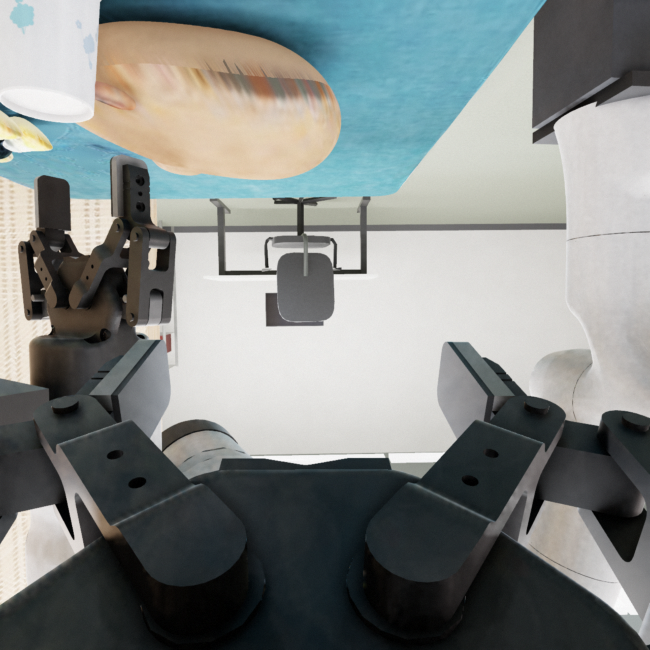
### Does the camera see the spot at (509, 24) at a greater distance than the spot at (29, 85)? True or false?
true

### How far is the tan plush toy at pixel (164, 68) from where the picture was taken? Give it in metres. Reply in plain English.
The depth is 0.321 meters.

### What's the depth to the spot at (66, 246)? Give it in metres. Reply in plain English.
Its depth is about 0.346 meters.

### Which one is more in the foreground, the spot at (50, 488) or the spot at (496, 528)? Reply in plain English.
The spot at (496, 528) is the nearer one.

